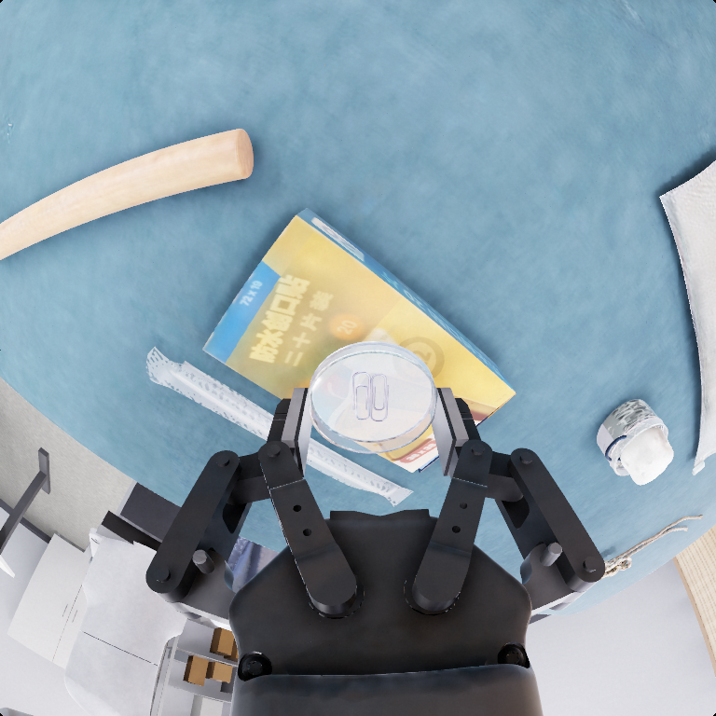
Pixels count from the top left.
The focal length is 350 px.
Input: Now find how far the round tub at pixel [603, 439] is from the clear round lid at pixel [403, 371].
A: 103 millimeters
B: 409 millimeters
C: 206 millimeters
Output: C
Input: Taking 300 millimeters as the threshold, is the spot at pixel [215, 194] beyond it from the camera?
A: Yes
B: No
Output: B
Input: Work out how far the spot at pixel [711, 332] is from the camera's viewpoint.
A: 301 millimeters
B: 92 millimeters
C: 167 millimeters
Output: C
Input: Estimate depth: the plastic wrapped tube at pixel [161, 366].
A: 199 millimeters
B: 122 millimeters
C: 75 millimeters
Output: A
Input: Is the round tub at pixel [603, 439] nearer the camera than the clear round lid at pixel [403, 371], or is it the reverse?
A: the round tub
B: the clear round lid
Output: B
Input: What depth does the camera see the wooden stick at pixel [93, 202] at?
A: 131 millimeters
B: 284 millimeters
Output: A
